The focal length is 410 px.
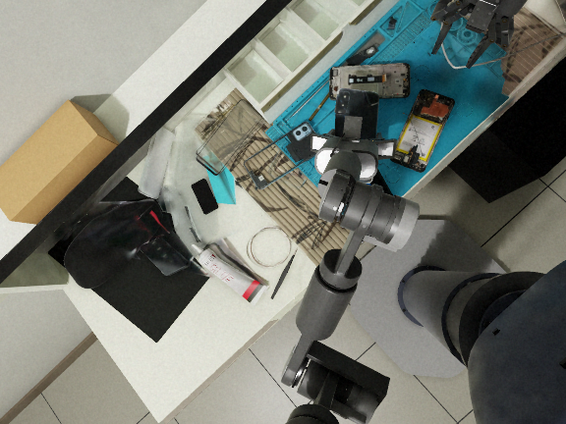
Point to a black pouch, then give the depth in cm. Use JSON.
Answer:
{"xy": [122, 231], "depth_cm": 90.1}

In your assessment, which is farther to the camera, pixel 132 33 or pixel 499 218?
pixel 499 218

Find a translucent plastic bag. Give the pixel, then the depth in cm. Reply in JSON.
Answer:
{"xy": [177, 198], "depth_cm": 90.8}

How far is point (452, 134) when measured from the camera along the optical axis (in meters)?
0.819

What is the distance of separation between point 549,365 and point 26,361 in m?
1.572

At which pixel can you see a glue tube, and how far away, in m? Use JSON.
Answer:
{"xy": [237, 284], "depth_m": 0.847}

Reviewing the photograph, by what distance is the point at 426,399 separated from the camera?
1.446m

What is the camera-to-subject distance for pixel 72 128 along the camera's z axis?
662 mm

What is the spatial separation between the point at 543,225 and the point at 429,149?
2.962 feet

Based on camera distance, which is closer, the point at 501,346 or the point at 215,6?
the point at 501,346

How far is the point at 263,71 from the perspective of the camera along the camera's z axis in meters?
0.907

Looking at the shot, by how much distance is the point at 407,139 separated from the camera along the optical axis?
0.827 metres

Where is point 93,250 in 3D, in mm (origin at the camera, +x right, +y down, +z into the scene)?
(-415, 85, 908)

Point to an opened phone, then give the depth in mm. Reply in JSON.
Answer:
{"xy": [425, 132], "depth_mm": 823}

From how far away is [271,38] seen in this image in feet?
2.999

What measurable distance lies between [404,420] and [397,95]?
1.162 m

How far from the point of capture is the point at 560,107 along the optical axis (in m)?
1.058

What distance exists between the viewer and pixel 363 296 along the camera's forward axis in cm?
149.0

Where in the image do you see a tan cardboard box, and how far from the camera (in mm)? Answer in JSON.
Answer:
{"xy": [46, 157], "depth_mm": 664}

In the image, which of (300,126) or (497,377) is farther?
(300,126)

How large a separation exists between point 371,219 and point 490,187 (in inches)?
43.37

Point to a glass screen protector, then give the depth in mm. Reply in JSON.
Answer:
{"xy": [221, 151], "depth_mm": 904}

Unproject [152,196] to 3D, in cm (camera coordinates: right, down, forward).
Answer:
(-28.1, -3.3, 89.3)
